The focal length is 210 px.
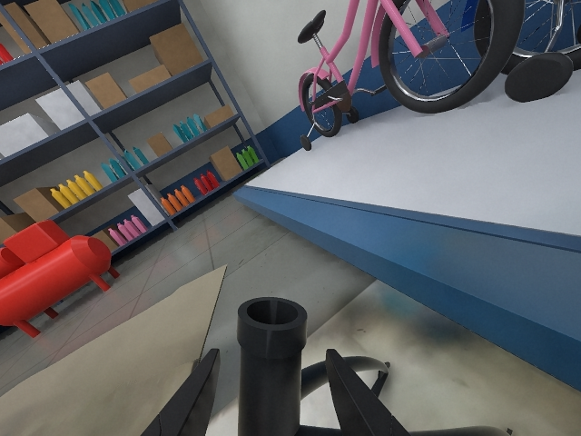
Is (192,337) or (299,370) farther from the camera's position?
(192,337)

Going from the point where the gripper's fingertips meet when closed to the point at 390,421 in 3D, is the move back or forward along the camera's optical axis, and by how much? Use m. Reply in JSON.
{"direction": "back", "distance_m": 0.032}

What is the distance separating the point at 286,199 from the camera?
733 millimetres

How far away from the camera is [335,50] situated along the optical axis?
95.0 cm

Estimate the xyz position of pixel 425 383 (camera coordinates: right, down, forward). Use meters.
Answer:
(0.162, 0.206, 0.278)

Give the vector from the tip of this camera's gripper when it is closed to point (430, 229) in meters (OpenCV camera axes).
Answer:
(0.201, -0.054, 0.211)

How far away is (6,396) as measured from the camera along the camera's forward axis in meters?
0.69

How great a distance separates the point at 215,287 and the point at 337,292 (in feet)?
1.44

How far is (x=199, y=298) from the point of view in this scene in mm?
677

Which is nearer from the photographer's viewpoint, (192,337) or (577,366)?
(577,366)

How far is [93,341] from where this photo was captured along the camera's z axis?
758 millimetres

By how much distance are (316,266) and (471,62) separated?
3.221 feet

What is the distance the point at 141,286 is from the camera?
41.36 inches

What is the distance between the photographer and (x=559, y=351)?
0.600 ft

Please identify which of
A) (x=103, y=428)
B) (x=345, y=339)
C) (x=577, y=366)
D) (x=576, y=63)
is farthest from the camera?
(x=576, y=63)

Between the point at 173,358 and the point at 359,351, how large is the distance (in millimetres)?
453

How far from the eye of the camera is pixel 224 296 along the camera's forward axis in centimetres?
62.3

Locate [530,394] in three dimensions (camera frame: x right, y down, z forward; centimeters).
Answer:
(24.1, 18.1, 24.2)

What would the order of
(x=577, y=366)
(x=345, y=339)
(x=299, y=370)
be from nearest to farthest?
1. (x=299, y=370)
2. (x=577, y=366)
3. (x=345, y=339)

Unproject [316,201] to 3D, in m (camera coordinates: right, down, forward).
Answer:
(0.064, -0.046, 0.591)

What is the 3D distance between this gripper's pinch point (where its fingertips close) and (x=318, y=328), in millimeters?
333

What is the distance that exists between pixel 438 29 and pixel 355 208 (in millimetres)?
641

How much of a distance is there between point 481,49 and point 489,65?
9.1cm

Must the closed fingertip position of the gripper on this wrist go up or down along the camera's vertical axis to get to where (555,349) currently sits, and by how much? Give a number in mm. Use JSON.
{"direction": "down", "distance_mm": 30}

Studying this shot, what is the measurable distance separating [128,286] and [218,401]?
118.6 cm

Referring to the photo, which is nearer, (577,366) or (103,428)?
(577,366)

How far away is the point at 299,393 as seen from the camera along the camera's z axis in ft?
0.32
